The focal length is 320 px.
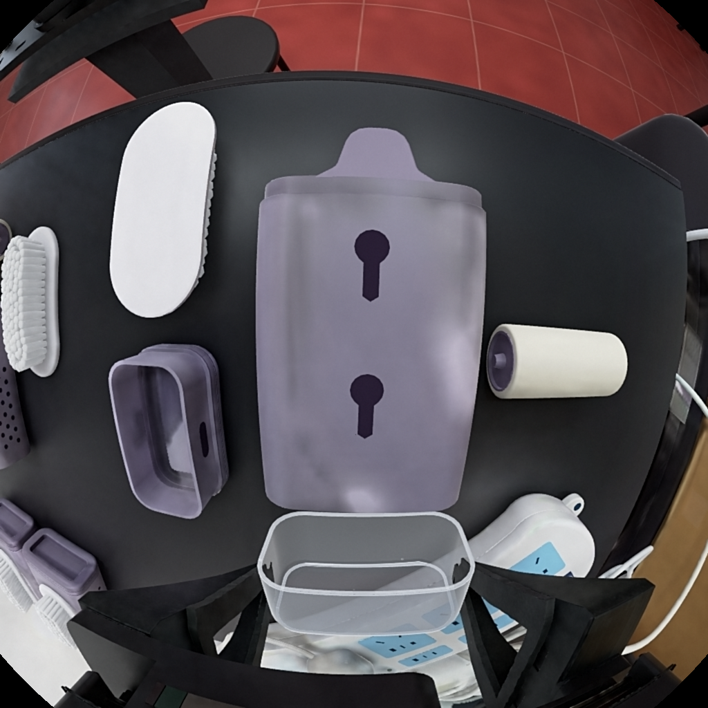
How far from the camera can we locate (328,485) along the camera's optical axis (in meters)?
0.098

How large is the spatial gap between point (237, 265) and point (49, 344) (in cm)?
13.4

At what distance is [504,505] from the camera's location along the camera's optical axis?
14.9cm

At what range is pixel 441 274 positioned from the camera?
86mm

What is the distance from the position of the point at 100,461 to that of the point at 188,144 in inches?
7.17

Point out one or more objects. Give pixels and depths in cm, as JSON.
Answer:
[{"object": "purple housing", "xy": [324, 330], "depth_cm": 8.9}, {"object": "white brush", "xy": [153, 246], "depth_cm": 10.3}, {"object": "roller", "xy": [602, 359], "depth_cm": 10.4}]

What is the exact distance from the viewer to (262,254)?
0.291 feet

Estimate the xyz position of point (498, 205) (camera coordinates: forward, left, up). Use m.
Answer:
(0.122, -0.064, 0.066)

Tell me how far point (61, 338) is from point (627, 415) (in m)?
0.340

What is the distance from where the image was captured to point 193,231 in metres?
0.102

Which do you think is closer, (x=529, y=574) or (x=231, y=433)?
(x=529, y=574)

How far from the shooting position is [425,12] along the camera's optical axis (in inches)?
25.69

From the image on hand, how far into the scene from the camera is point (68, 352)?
0.440 feet

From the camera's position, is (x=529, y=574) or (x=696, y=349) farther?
(x=696, y=349)

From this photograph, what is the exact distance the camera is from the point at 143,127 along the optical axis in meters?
0.092

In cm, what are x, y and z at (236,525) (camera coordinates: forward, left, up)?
(15.1, 6.5, -9.5)

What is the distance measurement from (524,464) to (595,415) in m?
0.051

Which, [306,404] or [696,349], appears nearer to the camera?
[306,404]
